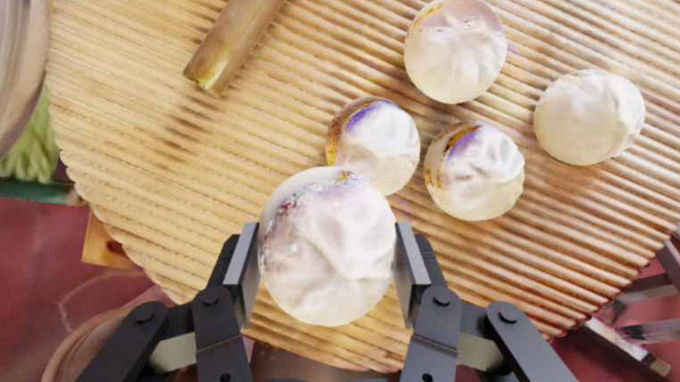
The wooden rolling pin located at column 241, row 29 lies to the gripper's left.
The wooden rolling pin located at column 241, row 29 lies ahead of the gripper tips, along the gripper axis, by 10 centimeters.
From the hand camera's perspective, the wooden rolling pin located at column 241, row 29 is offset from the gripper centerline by 8 centimeters up.
